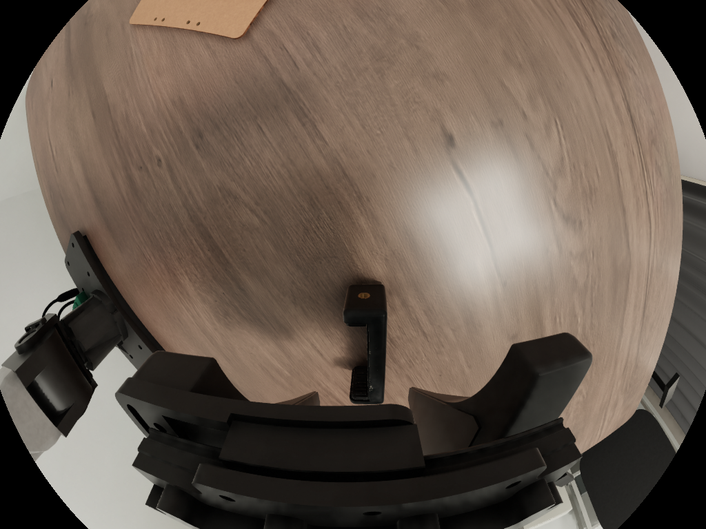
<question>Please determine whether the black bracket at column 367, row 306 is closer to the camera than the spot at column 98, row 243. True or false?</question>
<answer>True.</answer>
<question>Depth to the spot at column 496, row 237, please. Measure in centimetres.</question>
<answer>15.0 centimetres.</answer>
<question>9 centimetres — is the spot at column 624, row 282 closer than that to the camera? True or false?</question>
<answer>False.</answer>
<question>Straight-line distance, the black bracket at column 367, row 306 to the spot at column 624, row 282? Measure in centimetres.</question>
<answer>26.0 centimetres.</answer>
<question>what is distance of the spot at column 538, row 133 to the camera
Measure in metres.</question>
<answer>0.121 metres.</answer>
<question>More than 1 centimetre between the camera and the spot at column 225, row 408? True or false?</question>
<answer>True.</answer>
